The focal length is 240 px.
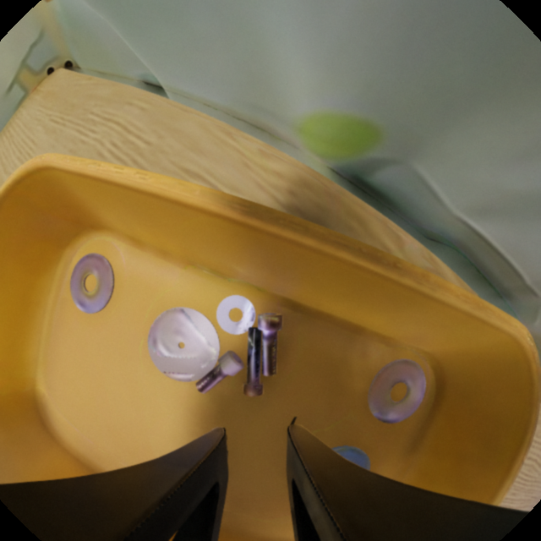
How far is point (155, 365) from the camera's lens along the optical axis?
9.6 centimetres

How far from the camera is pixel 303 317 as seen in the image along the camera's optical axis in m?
0.102

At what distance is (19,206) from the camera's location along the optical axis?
0.062m

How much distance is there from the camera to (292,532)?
8.1 cm

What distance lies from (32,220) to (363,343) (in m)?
0.164

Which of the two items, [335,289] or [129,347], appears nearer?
[335,289]

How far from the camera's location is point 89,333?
0.326 feet

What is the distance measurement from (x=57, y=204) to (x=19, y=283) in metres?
0.048

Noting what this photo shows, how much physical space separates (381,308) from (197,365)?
77mm

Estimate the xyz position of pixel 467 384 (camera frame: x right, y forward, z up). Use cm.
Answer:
(9.0, 7.7, -5.2)

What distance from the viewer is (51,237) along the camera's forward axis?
8.8 cm

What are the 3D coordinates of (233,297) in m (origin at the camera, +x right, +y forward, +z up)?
(-0.015, 0.102, -0.011)

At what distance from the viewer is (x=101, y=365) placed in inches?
3.82

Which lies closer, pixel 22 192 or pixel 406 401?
pixel 22 192

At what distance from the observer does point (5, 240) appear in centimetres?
6.3

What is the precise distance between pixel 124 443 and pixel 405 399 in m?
0.145

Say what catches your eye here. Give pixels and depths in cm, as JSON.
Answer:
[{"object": "bolt", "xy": [254, 378], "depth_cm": 9.2}, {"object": "smallest silver washer", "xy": [239, 300], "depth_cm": 10.1}]
